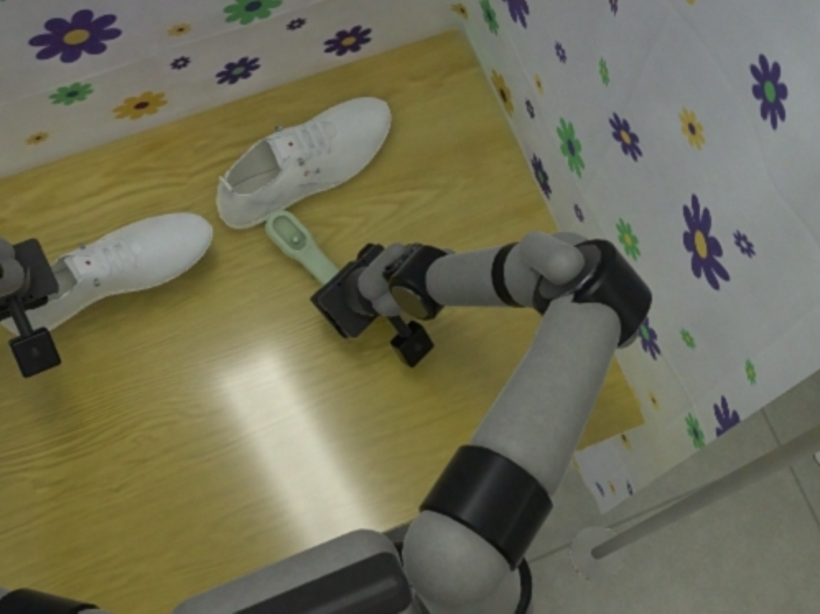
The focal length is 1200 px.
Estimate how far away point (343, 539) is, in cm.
98.4
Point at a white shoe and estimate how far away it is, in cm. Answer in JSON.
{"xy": [260, 181], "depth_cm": 155.6}
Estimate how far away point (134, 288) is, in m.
1.434
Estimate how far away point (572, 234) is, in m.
1.101
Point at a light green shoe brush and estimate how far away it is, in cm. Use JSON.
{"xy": [287, 234], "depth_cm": 150.5}
